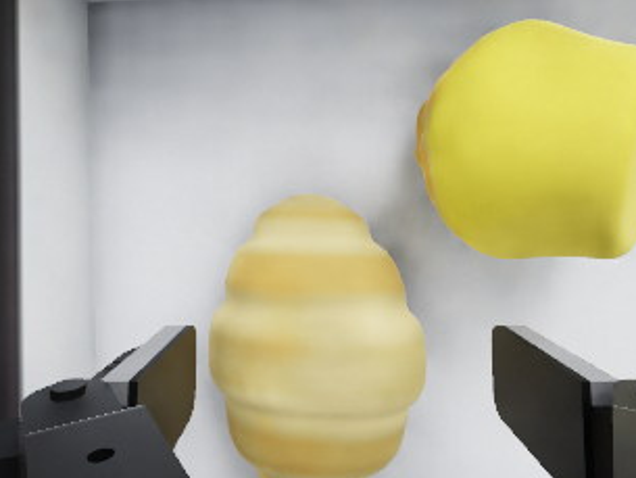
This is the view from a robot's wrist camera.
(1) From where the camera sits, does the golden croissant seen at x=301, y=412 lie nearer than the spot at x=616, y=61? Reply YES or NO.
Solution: NO
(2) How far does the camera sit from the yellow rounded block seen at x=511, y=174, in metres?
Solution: about 0.100 m
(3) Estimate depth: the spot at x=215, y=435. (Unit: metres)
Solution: about 0.162 m
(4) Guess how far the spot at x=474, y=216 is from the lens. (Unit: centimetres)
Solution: about 11.0 cm
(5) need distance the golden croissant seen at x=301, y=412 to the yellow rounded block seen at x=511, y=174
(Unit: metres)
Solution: about 0.078 m
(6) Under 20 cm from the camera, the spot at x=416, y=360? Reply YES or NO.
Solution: YES
